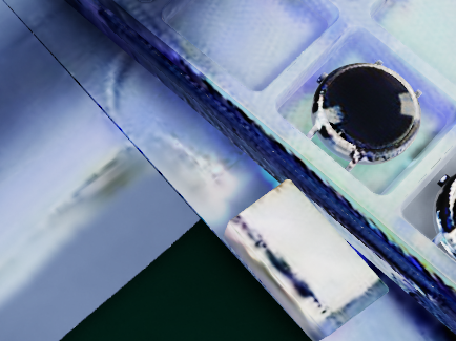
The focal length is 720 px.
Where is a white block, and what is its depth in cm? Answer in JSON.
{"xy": [286, 233], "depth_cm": 28.4}
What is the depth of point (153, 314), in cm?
30.1
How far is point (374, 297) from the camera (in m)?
0.275
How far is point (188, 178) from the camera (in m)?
0.318
